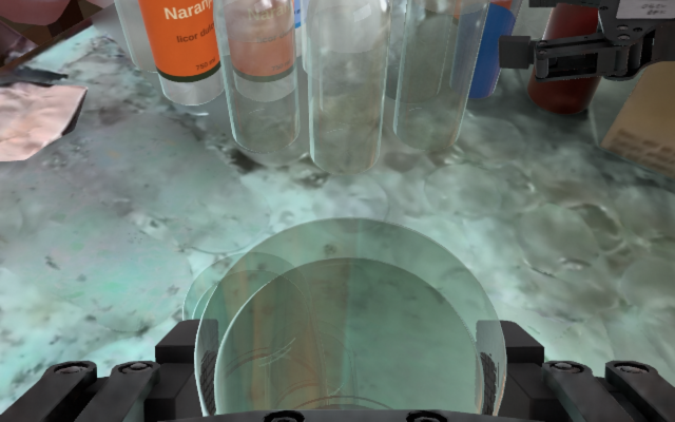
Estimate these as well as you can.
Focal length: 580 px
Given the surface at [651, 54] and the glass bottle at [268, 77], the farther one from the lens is the glass bottle at [268, 77].
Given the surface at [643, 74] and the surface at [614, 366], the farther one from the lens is the surface at [643, 74].
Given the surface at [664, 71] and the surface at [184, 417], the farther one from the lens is the surface at [664, 71].
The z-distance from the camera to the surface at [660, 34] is 325 mm.
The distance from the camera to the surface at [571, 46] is 329 mm.
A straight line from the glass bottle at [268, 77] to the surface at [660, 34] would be 315 mm long.
